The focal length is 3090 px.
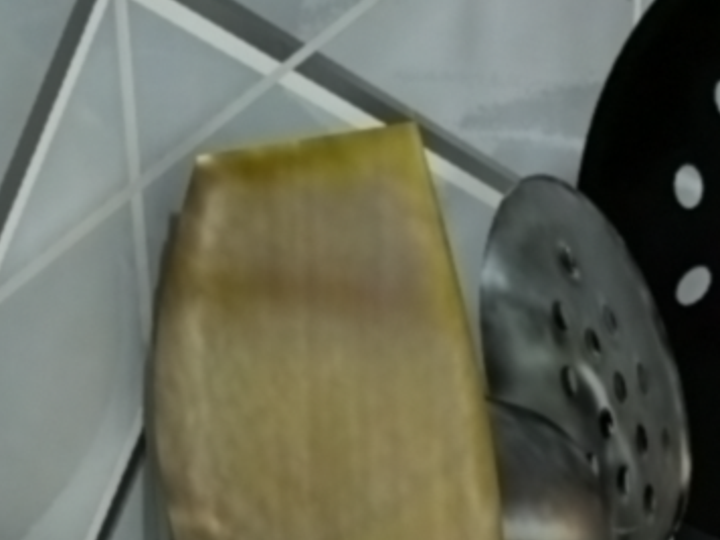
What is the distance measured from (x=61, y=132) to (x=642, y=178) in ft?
0.38

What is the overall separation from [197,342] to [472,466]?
0.170 feet

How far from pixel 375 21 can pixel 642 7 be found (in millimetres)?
98

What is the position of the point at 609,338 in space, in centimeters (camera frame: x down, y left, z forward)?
(1.1, -4.0, 49.2)

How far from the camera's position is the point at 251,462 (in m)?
0.45

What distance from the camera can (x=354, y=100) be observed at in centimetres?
49.2

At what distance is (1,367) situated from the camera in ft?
1.42

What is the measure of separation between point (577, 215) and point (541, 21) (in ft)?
0.21

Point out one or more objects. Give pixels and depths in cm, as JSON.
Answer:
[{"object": "wooden spatula", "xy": [332, 259], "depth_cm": 43.0}, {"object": "metal skimmer", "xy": [520, 358], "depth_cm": 52.3}]

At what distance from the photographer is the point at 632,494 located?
1.606 ft

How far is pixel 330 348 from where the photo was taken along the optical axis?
43.3 cm

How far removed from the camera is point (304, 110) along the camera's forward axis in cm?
48.0

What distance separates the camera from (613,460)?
49.7 centimetres

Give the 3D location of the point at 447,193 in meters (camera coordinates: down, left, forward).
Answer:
(-0.013, -0.015, 0.530)

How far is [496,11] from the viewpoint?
1.720 ft
